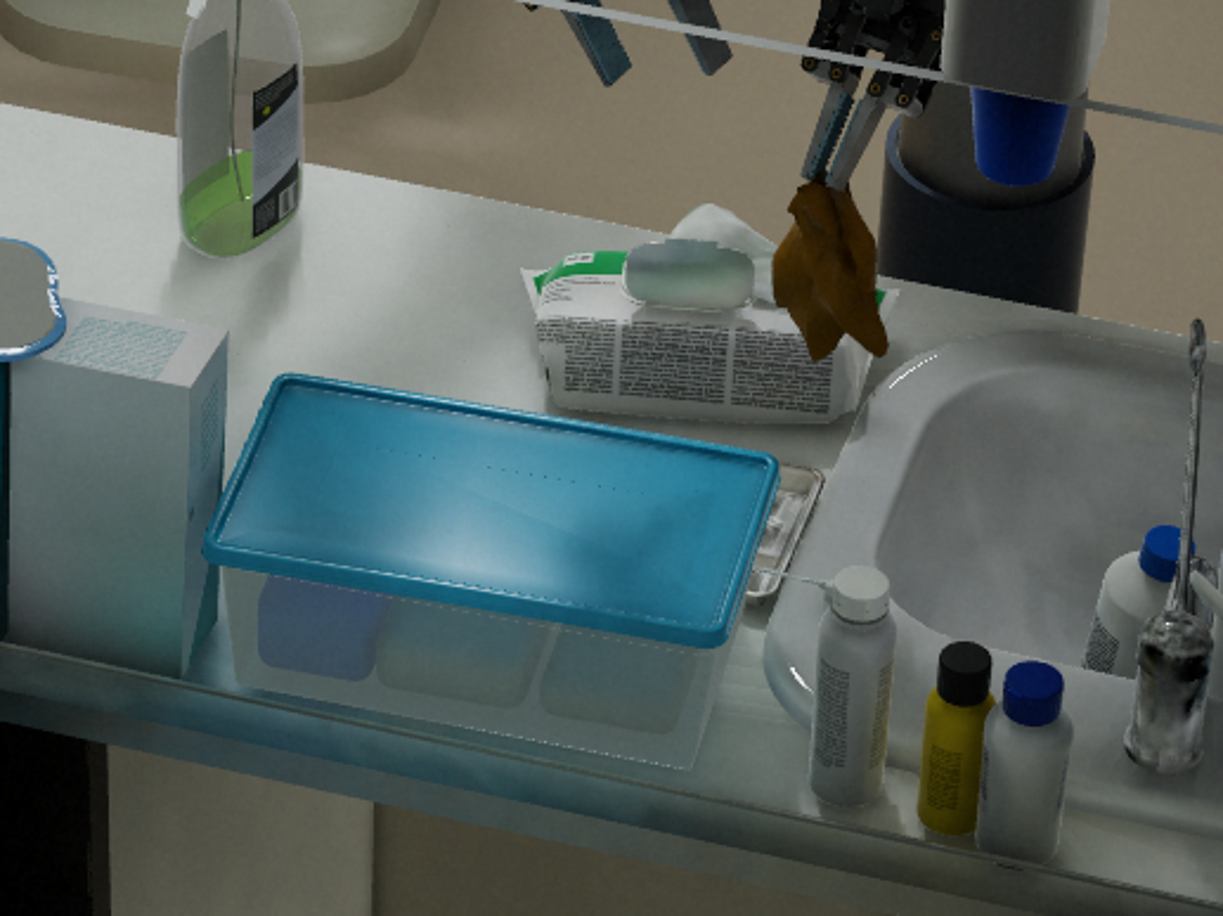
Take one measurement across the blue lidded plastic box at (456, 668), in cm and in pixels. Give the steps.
Actual size ≈ 32.6 cm
Endpoints: (234, 663), (723, 674)
Apparent size = √((723 - 234)² + (674 - 663)²) = 489 px
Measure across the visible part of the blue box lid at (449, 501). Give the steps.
Actual size ≈ 34.3 cm
Endpoints: (234, 464), (756, 554)
Apparent size = √((756 - 234)² + (554 - 464)²) = 530 px
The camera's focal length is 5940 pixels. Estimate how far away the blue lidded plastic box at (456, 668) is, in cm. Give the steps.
Distance from the camera = focal length · actual size / apparent size = 5940 · 32.6 / 489 = 396.0 cm
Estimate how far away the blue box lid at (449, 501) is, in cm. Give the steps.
Distance from the camera = focal length · actual size / apparent size = 5940 · 34.3 / 530 = 384.4 cm
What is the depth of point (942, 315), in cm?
418.6
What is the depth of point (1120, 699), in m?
3.839
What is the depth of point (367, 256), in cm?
421.6
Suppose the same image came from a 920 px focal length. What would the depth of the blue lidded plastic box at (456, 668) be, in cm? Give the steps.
Distance from the camera = focal length · actual size / apparent size = 920 · 32.6 / 489 = 61.3 cm
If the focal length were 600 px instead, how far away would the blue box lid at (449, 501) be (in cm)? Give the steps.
Distance from the camera = focal length · actual size / apparent size = 600 · 34.3 / 530 = 38.8 cm
